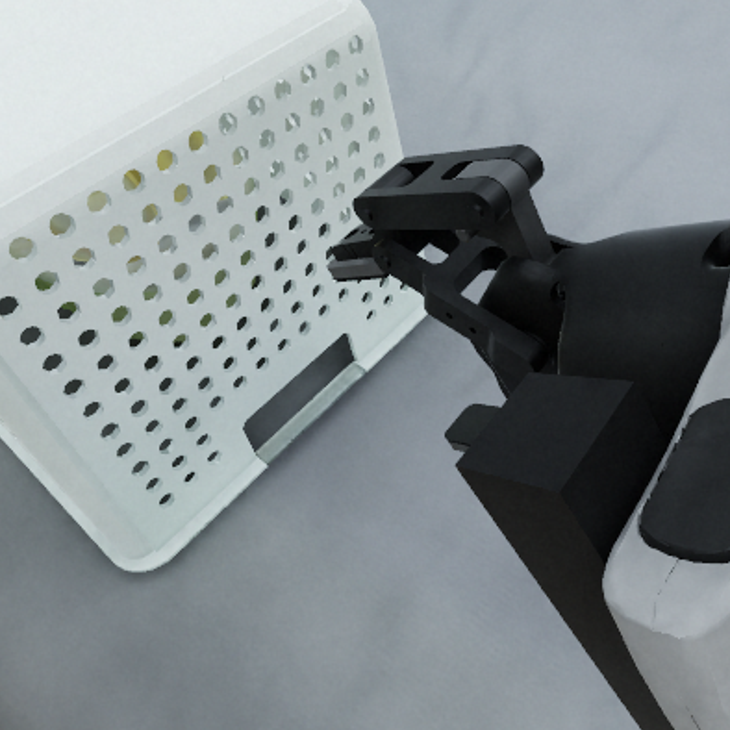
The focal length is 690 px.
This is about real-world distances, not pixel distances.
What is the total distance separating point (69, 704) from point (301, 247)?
29.6 centimetres

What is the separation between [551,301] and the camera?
0.595 ft

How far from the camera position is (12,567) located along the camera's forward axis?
388mm

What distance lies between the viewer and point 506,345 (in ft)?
0.65

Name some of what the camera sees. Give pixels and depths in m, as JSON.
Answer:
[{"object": "white plastic basket", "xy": [23, 60], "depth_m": 0.276}]

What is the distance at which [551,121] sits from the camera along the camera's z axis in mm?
553

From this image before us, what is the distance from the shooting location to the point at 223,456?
0.38 m

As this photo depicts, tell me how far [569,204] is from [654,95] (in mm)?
168

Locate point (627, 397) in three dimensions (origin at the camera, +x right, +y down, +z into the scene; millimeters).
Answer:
(45, 5, 113)

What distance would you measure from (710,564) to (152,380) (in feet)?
0.86

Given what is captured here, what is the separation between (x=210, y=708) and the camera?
13.45 inches

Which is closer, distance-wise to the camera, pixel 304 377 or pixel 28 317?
pixel 28 317

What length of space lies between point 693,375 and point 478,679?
246 millimetres

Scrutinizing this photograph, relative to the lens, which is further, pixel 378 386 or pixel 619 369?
pixel 378 386

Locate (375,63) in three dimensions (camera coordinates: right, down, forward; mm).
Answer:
(5, -143, 314)

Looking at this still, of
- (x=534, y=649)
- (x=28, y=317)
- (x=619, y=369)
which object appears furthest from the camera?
(x=534, y=649)

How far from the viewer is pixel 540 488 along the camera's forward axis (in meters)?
0.11

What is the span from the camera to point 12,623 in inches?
14.67
